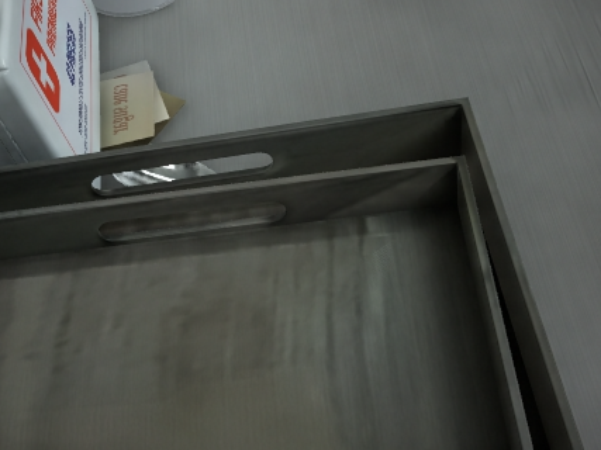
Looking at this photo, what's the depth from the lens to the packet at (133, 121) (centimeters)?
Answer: 67
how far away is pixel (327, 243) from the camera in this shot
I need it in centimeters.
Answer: 53
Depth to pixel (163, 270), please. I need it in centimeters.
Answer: 53
